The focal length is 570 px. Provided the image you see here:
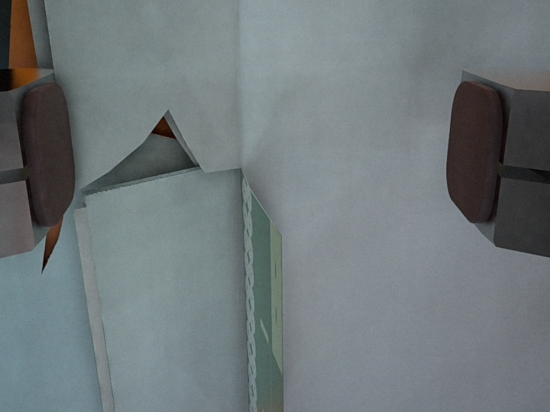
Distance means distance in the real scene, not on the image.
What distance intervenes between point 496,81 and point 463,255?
0.364 feet

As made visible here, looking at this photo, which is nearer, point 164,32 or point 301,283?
point 164,32

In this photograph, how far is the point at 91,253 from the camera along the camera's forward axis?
0.531ft

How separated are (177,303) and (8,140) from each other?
8.8cm

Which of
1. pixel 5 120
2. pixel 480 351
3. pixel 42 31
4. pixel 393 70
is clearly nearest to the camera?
pixel 5 120

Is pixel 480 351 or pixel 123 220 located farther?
pixel 480 351

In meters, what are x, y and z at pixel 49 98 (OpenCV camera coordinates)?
(-0.049, -0.024, 0.126)

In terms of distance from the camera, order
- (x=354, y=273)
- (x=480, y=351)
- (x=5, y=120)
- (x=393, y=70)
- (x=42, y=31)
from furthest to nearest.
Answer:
(x=480, y=351), (x=354, y=273), (x=393, y=70), (x=42, y=31), (x=5, y=120)

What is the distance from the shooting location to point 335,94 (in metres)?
0.186

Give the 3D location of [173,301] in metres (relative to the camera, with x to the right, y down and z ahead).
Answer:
(-0.032, 0.031, 0.183)

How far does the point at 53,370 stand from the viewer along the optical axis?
20.2 centimetres

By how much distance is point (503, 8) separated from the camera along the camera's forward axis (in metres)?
0.192

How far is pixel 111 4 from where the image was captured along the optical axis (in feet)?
0.476

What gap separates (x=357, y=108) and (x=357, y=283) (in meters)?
0.065

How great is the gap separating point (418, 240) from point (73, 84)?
13.1 cm

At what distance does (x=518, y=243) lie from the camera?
0.118 metres

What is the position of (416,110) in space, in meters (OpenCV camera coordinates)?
(0.048, -0.032, 0.195)

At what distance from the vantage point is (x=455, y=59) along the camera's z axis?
19.3cm

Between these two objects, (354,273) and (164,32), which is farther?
(354,273)

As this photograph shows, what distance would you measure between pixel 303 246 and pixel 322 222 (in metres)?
0.011

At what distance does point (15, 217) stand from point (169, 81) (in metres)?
0.063

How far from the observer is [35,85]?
0.124m

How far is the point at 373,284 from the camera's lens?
0.212m
